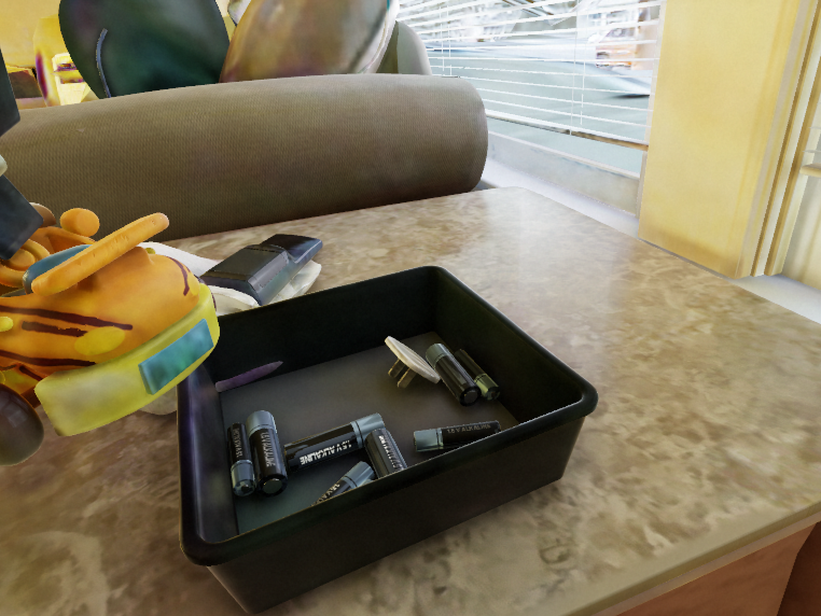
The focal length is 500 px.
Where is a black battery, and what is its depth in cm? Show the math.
Location: (303, 447)
Opposite edges: (286, 459), (384, 424)
Apparent size = √((384 − 286)² + (459 − 424)²) = 104 px
Actual size ≈ 5.0 cm
Depth = focal length × actual size / apparent size = 500 × 5.0 / 104 = 24.0 cm
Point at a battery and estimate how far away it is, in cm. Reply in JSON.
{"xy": [463, 390], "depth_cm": 27.4}
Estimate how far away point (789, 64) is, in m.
0.411
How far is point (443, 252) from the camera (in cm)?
49.9
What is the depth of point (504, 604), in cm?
19.0
